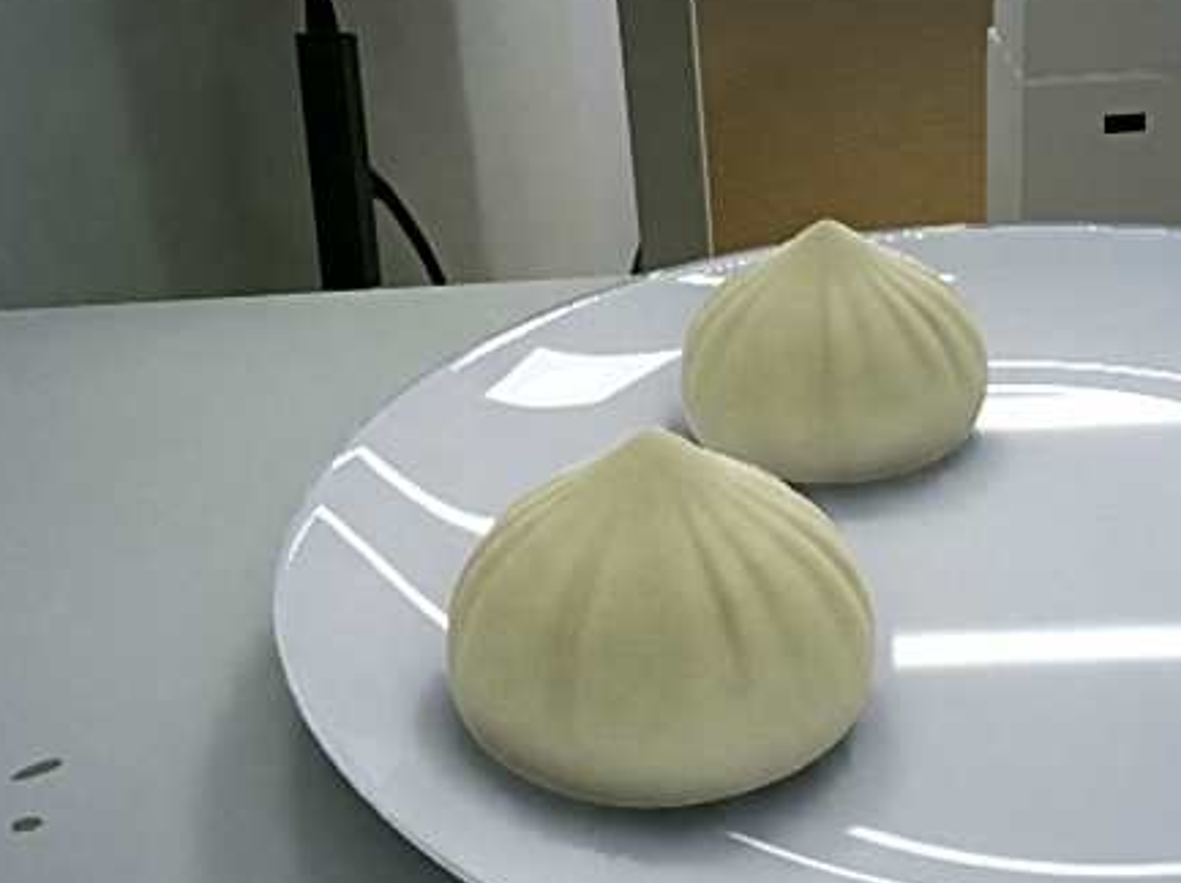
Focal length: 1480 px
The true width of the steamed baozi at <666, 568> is 72 mm.
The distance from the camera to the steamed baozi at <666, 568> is 240 mm.
